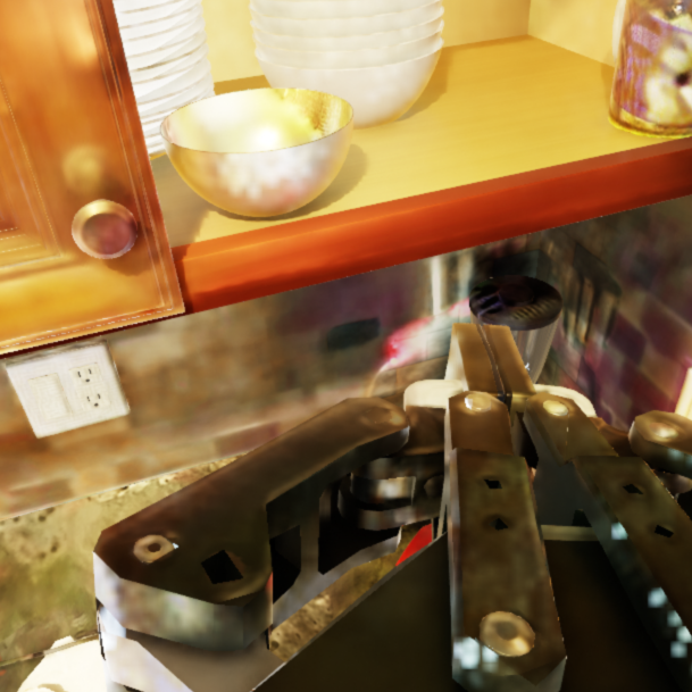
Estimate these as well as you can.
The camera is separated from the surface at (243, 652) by 3.3 inches.
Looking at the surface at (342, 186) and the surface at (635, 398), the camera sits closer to the surface at (342, 186).
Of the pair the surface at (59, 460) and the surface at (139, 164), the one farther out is the surface at (59, 460).
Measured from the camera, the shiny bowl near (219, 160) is 15.2 inches away.
